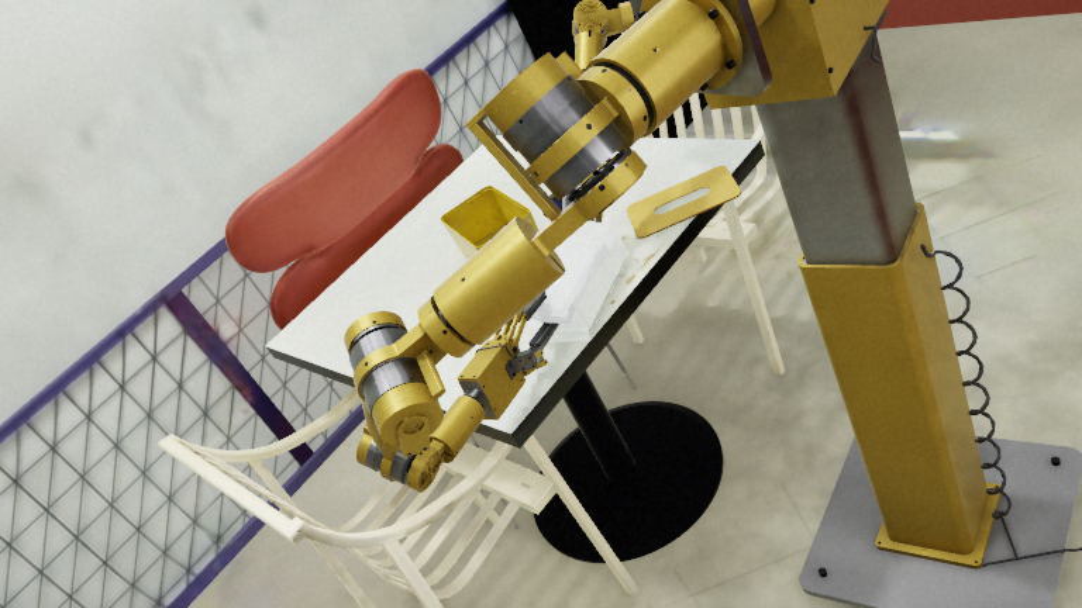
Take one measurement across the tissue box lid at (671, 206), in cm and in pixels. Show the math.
True size: about 20.7 cm
Edge pixels: (631, 224), (733, 179)
Size in the image = sqrt((733 - 631)^2 + (224 - 179)^2) = 111 px
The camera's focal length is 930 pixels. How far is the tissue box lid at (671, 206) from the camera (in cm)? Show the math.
Depth = focal length * true size / size in the image = 930 * 20.7 / 111 = 173.4 cm
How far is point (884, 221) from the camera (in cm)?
133.3
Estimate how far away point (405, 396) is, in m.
1.008
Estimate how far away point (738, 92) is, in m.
1.078
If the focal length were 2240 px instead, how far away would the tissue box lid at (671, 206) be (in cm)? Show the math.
Depth = focal length * true size / size in the image = 2240 * 20.7 / 111 = 417.7 cm
